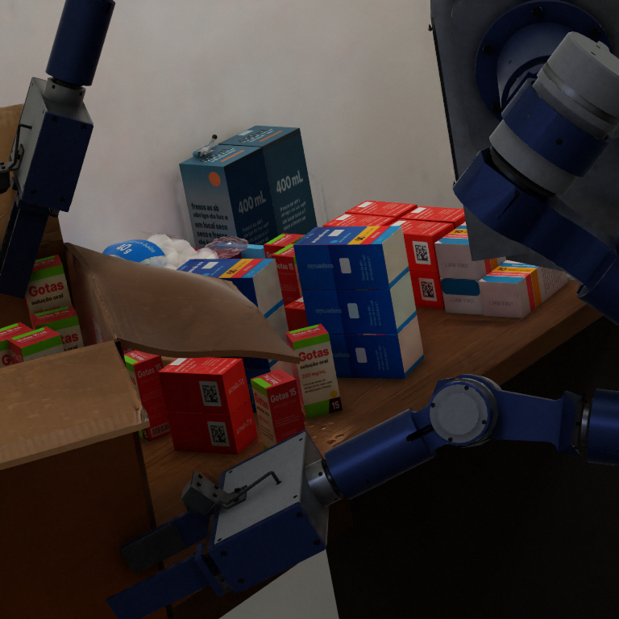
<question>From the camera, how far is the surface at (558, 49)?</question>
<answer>around 1.87 m</answer>
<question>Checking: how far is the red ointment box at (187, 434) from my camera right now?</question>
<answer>around 2.50 m</answer>
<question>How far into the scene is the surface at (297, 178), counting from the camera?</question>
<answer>around 2.99 m</answer>
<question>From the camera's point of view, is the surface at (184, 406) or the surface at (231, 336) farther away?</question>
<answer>the surface at (184, 406)</answer>
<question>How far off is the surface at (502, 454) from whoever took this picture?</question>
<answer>around 2.97 m</answer>
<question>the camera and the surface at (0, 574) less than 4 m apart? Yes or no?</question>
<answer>yes</answer>
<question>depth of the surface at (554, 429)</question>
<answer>around 1.96 m</answer>
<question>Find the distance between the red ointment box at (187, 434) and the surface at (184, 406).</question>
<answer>around 0.03 m</answer>
